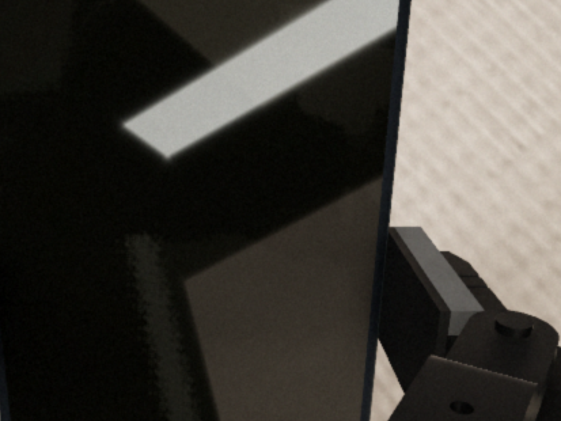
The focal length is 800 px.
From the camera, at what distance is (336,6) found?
0.431 ft

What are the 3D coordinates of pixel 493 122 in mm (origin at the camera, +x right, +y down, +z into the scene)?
(84, -34, 329)

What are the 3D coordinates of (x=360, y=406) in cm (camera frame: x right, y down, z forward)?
(1.6, 3.9, 15.9)

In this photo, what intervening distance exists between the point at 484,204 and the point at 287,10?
0.676ft

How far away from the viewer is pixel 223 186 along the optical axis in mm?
140

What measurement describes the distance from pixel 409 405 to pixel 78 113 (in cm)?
7.6

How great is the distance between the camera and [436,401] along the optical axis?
0.087 metres

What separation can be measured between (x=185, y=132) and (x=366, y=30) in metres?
0.034

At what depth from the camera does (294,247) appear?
14.6cm

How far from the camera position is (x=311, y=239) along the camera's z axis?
145 millimetres

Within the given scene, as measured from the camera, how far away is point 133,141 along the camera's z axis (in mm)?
135

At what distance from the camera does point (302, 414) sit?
15.8cm

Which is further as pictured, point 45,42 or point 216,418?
point 216,418

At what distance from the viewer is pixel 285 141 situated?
5.45 inches

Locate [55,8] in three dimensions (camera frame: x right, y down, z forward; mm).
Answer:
(-36, -32, 126)

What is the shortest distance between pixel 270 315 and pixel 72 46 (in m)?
0.060

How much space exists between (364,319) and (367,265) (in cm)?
1.1

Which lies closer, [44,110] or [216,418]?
[44,110]

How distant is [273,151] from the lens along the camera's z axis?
13.9 centimetres

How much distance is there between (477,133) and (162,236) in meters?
0.214
